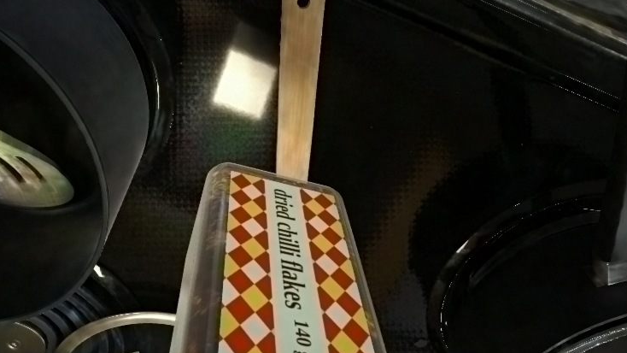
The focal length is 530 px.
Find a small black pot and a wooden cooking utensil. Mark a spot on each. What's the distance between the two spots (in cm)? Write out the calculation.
Small black pot: at (510, 302), depth ≈ 35.7 cm
Wooden cooking utensil: at (299, 117), depth ≈ 33.4 cm
Offset in the image plane ≈ 18.9 cm
Depth offset = 35.7 - 33.4 = 2.3 cm
Straight-line distance = sqrt(offset in the image plane^2 + depth offset^2) = sqrt(18.9^2 + 2.3^2) = 19.0 cm
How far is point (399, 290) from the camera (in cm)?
43.2
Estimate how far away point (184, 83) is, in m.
0.341
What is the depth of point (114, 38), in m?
0.282
